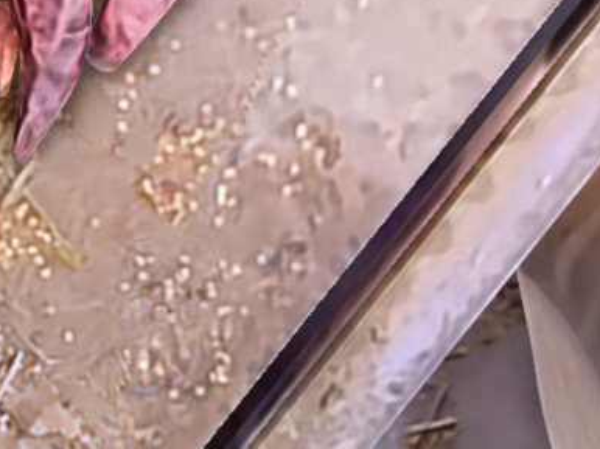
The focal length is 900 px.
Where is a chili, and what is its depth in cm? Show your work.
Position in the image: (55, 5)
Edge pixels: (14, 25), (91, 18)
Span in pixels = sqrt((91 - 14)**2 + (25 - 18)**2) = 77 px
Physical span ~ 2.8 cm
Distance = focal length * physical span / span in pixels = 900 * 2.8 / 77 = 32.7 cm
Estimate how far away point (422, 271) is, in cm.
36.0
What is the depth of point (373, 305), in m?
0.36
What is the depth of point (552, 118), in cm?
35.8
